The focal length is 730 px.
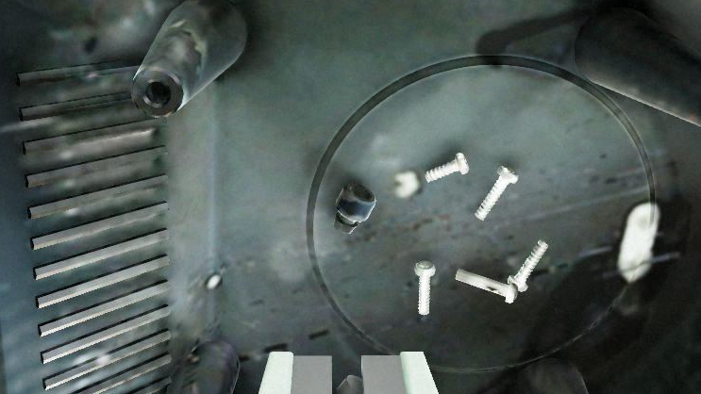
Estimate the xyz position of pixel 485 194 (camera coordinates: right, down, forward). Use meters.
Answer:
(0.034, -0.001, 0.185)

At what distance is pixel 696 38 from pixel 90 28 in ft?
0.433

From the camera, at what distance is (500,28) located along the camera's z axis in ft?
0.561

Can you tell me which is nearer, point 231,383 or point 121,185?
point 121,185

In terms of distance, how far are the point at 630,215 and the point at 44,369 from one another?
14.5 cm

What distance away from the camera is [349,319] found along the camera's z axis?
7.81 inches

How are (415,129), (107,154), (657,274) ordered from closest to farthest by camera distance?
(107,154), (415,129), (657,274)

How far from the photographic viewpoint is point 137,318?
0.577ft

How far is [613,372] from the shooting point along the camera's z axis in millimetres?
210

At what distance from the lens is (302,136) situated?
0.180 metres

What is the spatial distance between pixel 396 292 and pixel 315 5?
78 mm

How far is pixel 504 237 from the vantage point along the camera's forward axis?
0.624ft

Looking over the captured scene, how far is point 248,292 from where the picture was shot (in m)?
0.196

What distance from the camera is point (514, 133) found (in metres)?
0.179

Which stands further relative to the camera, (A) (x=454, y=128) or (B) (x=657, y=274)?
(B) (x=657, y=274)

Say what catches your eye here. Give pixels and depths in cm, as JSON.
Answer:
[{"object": "small grey stepped cylinder", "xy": [354, 205], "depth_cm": 17.6}]

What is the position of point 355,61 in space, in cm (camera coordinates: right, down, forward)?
(0.1, -3.2, 17.3)

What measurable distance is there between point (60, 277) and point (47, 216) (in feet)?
0.050
